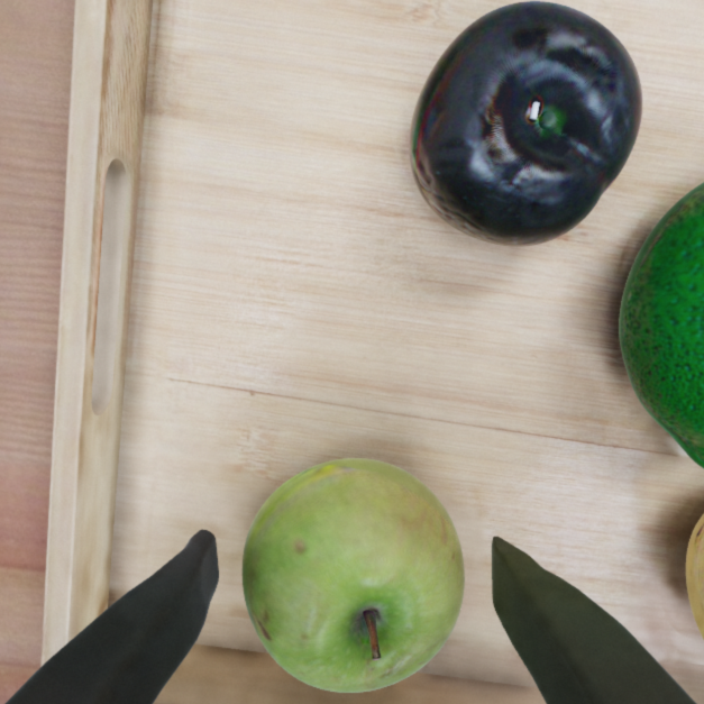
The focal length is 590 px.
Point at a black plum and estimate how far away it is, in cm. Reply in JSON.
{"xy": [557, 73], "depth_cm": 13.7}
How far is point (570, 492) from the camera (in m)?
0.220
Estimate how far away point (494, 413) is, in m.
0.214
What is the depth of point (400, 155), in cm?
19.7
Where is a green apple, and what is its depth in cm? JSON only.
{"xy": [325, 591], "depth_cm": 15.7}
